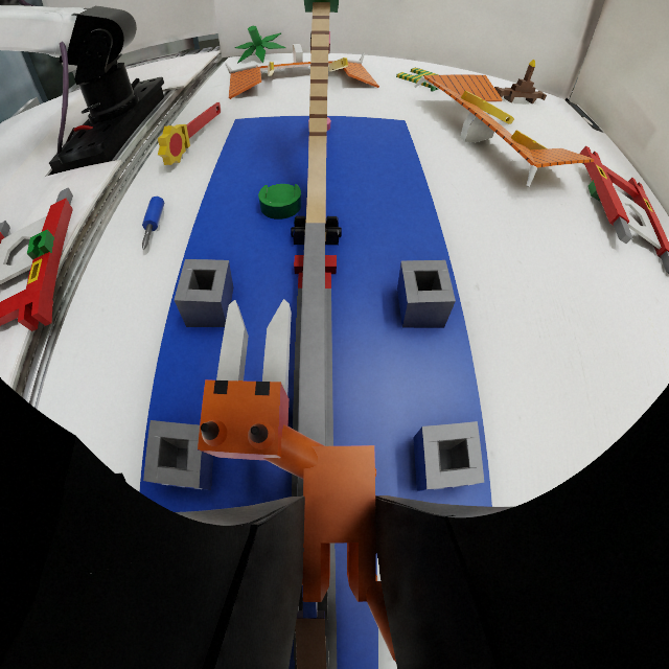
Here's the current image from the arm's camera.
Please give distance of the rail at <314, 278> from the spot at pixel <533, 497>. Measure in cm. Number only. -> 18.0
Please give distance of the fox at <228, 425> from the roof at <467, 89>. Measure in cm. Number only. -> 46.6
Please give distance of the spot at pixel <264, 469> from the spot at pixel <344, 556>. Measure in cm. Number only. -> 5.8
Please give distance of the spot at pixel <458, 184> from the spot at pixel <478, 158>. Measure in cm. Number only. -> 6.7
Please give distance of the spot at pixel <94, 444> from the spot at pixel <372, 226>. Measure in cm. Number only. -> 23.6
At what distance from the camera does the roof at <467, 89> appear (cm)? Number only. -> 34.0
